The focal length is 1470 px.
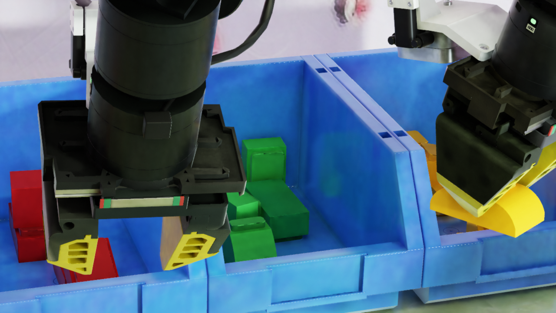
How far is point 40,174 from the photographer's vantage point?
1087mm

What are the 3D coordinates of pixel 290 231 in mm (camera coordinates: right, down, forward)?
(9, 57, 1112)

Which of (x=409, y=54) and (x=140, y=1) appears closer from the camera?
(x=140, y=1)

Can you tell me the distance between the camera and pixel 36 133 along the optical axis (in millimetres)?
1120

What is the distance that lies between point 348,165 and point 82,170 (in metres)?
0.374

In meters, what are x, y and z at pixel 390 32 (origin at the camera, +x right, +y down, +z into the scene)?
(0.106, -0.117, 1.393)

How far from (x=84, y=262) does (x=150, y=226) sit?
0.813 feet

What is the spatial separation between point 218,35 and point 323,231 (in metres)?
0.285

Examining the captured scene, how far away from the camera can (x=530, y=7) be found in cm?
82.0

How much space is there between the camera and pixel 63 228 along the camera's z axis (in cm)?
75.5

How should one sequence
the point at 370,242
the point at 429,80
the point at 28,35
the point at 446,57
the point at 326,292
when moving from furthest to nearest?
the point at 28,35 → the point at 429,80 → the point at 370,242 → the point at 326,292 → the point at 446,57

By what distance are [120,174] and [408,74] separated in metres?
0.503

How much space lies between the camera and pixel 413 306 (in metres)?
1.037

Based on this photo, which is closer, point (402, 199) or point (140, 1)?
point (140, 1)

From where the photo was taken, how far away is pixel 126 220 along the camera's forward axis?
1130 mm

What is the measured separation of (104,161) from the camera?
740 millimetres

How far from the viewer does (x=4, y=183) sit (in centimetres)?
112.8

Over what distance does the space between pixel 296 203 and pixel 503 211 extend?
26.8cm

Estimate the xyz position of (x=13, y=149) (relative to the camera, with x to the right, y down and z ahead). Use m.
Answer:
(-0.202, -0.005, 1.120)

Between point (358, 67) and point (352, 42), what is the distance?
205mm

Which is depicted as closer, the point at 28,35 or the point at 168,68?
the point at 168,68

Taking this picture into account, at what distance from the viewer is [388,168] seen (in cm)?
101.2

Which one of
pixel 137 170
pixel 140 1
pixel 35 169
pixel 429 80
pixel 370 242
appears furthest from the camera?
pixel 429 80
